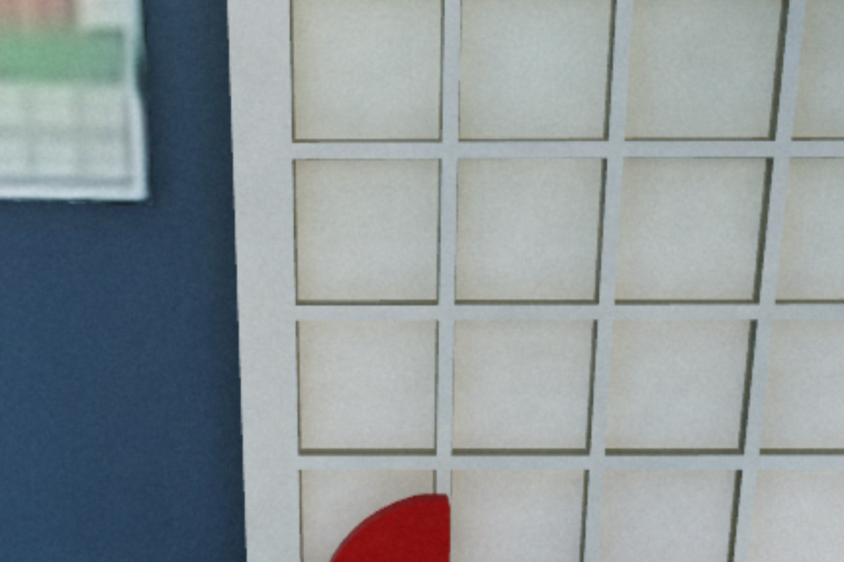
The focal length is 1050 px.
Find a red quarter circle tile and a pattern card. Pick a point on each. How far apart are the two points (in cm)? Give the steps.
Red quarter circle tile: pixel (410, 535), depth ~ 19.8 cm
Pattern card: pixel (10, 2), depth ~ 18.0 cm
Offset across the image ~ 11.7 cm
Depth offset = 19.8 - 18.0 = 1.8 cm
Distance = sqrt(offset across the image**2 + depth offset**2) = sqrt(11.7**2 + 1.8**2) = 11.8 cm
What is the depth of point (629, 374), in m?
0.196
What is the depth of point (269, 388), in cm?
19.5
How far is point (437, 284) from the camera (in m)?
0.192
